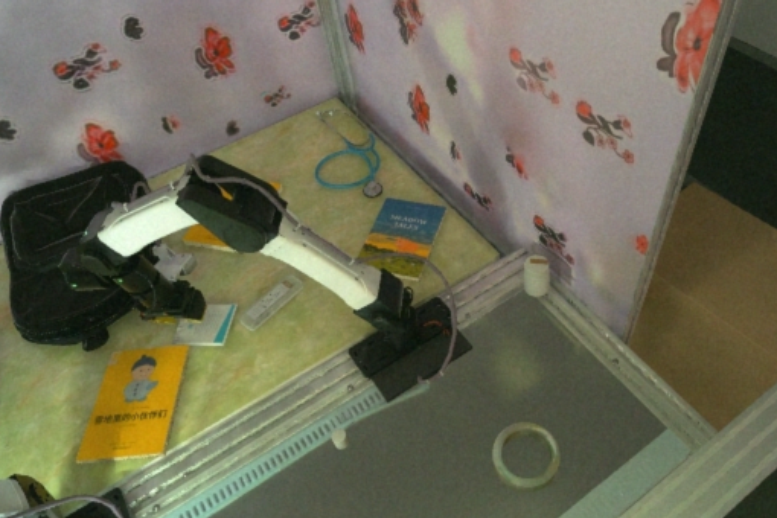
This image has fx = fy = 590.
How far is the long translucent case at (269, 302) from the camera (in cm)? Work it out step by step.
Real size: about 13.8 cm
Edge pixels: (243, 325), (298, 278)
Apparent size = sqrt((298 - 243)^2 + (325 - 278)^2) = 72 px
Depth = focal length * real size / apparent size = 590 * 13.8 / 72 = 113.1 cm
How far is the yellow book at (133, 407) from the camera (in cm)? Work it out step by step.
Real size: about 20.9 cm
Edge pixels: (120, 459), (148, 349)
Apparent size = sqrt((148 - 120)^2 + (459 - 349)^2) = 114 px
Depth = focal length * real size / apparent size = 590 * 20.9 / 114 = 108.2 cm
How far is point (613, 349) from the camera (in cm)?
105.9
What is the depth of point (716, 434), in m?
0.95
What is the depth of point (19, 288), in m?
1.14
